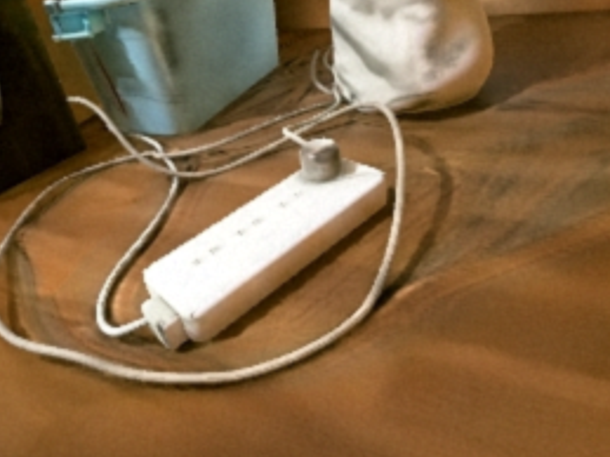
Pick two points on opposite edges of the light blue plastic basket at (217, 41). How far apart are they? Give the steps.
Real span ≈ 27.7 cm
Opposite edges: (87, 74), (275, 19)
Span in the image = sqrt((275 - 87)^2 + (74 - 19)^2) = 196 px
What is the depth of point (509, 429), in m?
0.222
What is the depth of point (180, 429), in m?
0.259
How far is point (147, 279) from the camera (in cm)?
32.8
